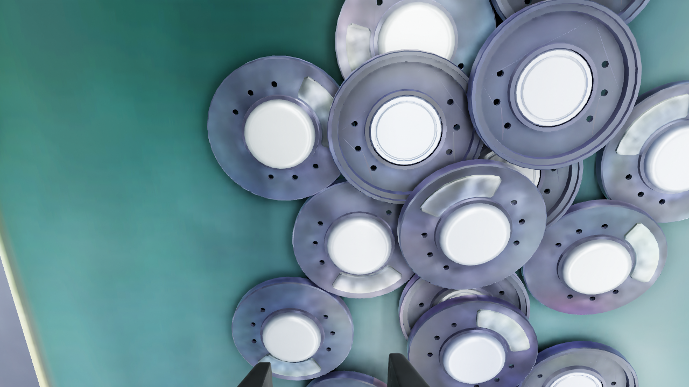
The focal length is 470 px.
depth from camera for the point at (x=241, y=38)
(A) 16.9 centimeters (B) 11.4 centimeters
(B) 11.4 centimeters

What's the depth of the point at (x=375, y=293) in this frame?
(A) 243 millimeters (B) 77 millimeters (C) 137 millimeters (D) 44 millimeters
(C) 137 millimeters

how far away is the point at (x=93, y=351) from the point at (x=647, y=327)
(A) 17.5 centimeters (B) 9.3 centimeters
(A) 17.5 centimeters

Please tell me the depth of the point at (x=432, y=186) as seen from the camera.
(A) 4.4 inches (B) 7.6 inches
(A) 4.4 inches

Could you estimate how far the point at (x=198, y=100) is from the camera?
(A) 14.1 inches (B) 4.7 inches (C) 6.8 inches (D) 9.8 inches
(B) 4.7 inches

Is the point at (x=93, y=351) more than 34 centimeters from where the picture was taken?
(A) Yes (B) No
(B) No

